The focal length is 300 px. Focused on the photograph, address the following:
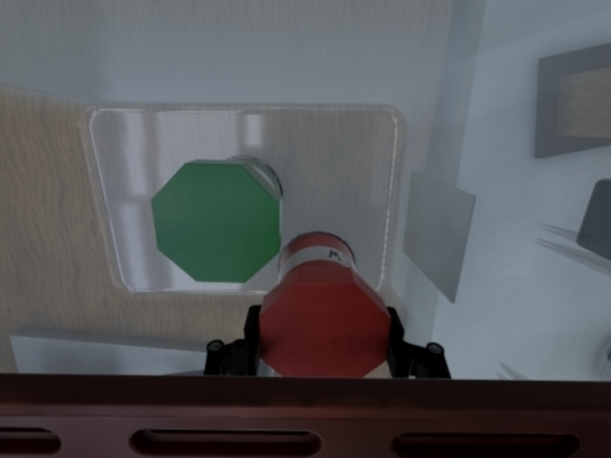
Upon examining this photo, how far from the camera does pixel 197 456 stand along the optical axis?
0.198ft

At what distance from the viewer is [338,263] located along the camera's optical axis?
164mm

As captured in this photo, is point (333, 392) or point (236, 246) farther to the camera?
point (236, 246)

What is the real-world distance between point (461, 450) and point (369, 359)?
84mm

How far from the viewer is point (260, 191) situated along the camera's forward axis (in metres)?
0.140

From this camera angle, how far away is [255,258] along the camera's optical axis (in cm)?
15.1

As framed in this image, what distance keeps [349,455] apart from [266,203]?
103 mm

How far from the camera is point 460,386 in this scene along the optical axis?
0.204 feet

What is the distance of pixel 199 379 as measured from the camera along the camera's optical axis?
0.205 ft

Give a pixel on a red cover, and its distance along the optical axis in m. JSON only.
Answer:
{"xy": [324, 329], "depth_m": 0.139}

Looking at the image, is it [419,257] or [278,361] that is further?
[419,257]

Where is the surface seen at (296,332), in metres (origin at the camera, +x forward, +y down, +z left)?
(0.140, 0.048, 0.004)

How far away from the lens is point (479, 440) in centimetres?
6.3

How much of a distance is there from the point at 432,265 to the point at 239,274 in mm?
104

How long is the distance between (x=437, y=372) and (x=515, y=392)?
6.4 cm

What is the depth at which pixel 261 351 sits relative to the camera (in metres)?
0.144

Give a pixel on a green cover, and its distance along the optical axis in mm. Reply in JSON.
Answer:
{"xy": [208, 215], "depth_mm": 143}

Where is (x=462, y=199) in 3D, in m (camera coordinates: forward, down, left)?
(0.137, -0.013, -0.071)
